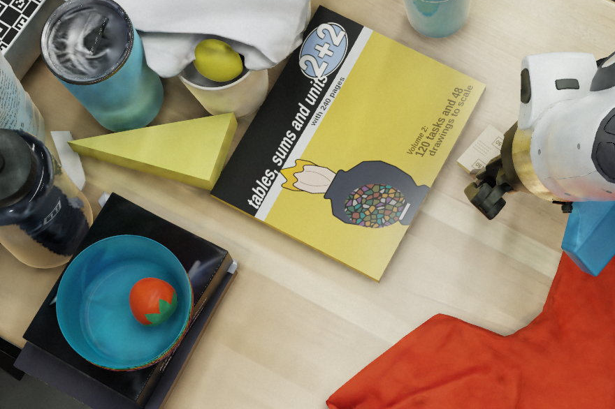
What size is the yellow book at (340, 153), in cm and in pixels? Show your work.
True size: about 22.8 cm
Edge pixels: (294, 239), (401, 43)
Apparent size = sqrt((401 - 294)^2 + (239 - 43)^2) = 223 px
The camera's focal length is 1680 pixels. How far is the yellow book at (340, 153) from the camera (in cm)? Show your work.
Depth = focal length * true size / apparent size = 1680 * 22.8 / 223 = 171.8 cm
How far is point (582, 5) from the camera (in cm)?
172.4
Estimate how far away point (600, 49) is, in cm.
170.7
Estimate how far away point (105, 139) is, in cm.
167.5
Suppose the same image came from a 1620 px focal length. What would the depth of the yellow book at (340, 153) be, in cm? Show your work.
Depth = focal length * true size / apparent size = 1620 * 22.8 / 223 = 165.6 cm
